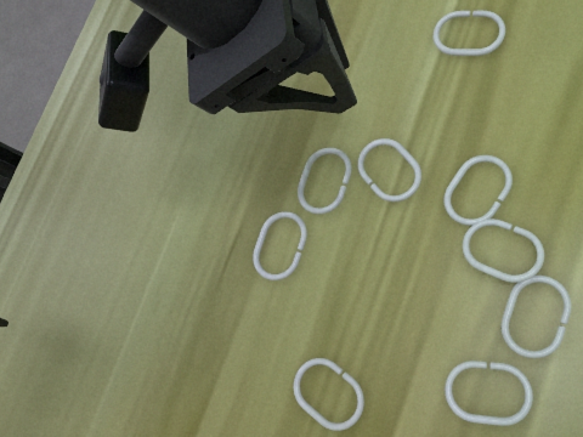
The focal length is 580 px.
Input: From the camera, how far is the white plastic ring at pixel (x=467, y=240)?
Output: 402 millimetres.
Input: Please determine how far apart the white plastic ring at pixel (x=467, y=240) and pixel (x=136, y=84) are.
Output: 239 millimetres.
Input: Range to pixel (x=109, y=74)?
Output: 319 millimetres.
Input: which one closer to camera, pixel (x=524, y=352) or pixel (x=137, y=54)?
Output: Pixel (x=137, y=54).
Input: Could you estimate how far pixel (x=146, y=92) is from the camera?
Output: 325 millimetres.
